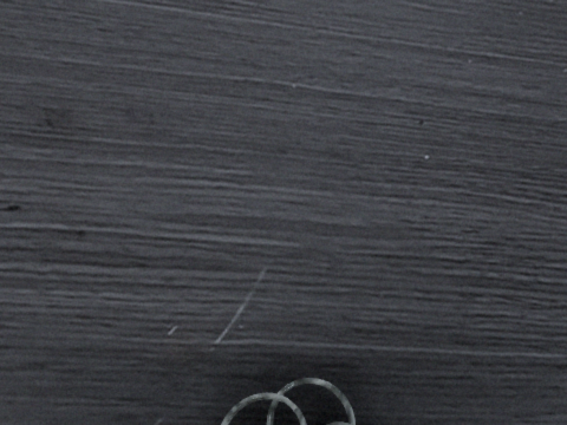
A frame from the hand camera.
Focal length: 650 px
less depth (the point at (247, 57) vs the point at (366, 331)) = The point at (366, 331)
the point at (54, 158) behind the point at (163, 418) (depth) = 3.3cm
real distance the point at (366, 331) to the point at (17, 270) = 10.1cm
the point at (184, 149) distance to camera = 21.5cm
